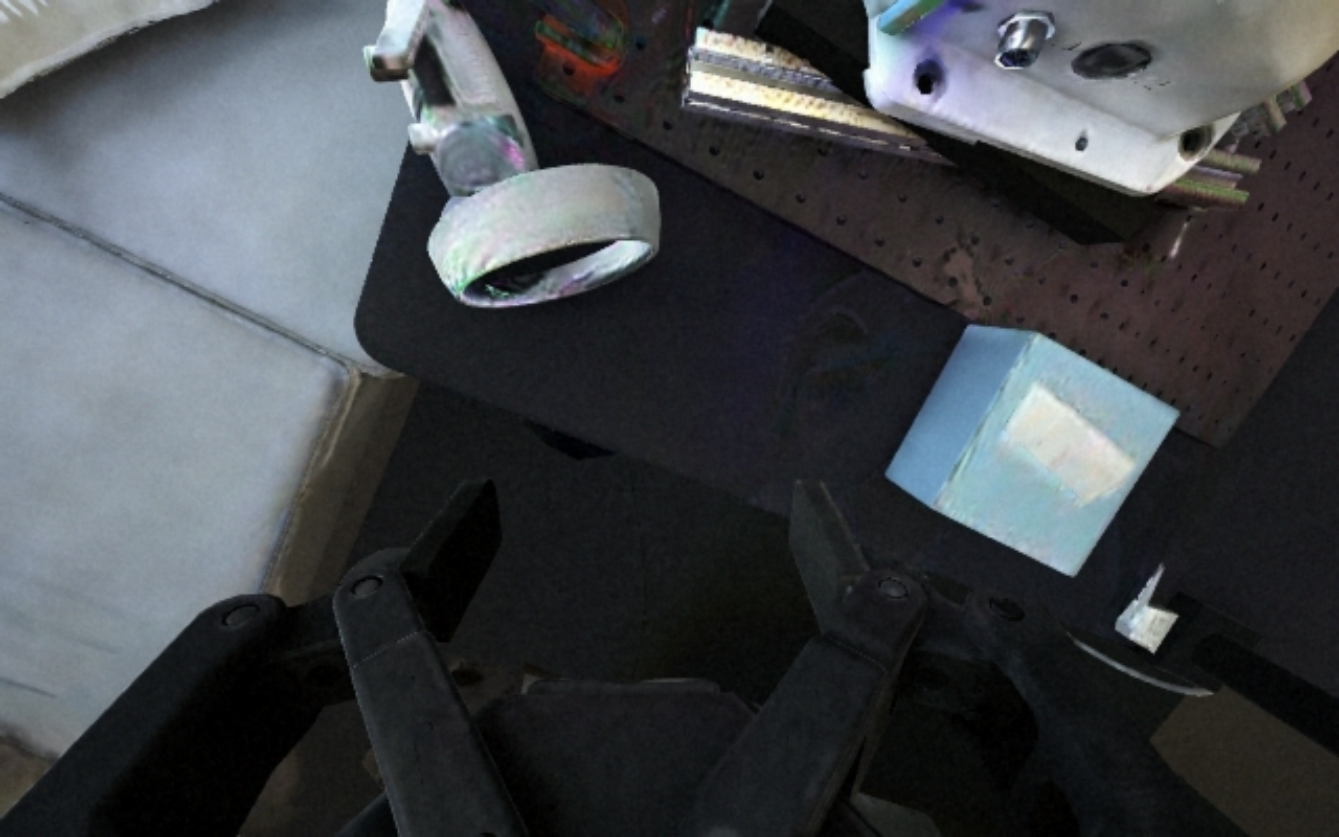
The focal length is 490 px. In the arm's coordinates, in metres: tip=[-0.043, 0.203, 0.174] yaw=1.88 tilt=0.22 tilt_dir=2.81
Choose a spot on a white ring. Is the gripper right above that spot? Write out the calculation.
White ring: pixel (568, 204)
Where the gripper would land: (625, 389)
Offset right in the picture ~ -0.023 m
Offset up in the picture ~ 0.086 m
Picture right, in the arm's axes = (cos(yaw), sin(yaw)) = (cos(1.88), sin(1.88)) = (-0.304, 0.953)
Picture up, in the arm's axes = (-sin(yaw), cos(yaw)) = (-0.953, -0.304)
Move = offset right * picture right + offset up * picture up = -0.023 * (-0.304, 0.953) + 0.086 * (-0.953, -0.304) = (-0.075, -0.048) m
New position = tip + move = (-0.043, 0.203) + (-0.075, -0.048) = (-0.118, 0.155) m
Distance to move = sqrt((-0.075)**2 + (-0.048)**2) = 0.089 m
Lined up (within 0.02 m)? 0.089 >= 0.02, so no
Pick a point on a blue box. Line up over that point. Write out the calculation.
Blue box: pixel (1001, 398)
Where the gripper would land: (625, 389)
Offset right in the picture ~ 0.194 m
Offset up in the picture ~ 0.001 m
Picture right, in the arm's axes = (cos(yaw), sin(yaw)) = (cos(1.88), sin(1.88)) = (-0.304, 0.953)
Picture up, in the arm's axes = (-sin(yaw), cos(yaw)) = (-0.953, -0.304)
Move = offset right * picture right + offset up * picture up = 0.194 * (-0.304, 0.953) + 0.001 * (-0.953, -0.304) = (-0.060, 0.185) m
New position = tip + move = (-0.043, 0.203) + (-0.060, 0.185) = (-0.103, 0.388) m
Distance to move = sqrt((-0.060)**2 + 0.185**2) = 0.194 m
Lined up before moving (within 0.02 m)? 0.194 >= 0.02, so no
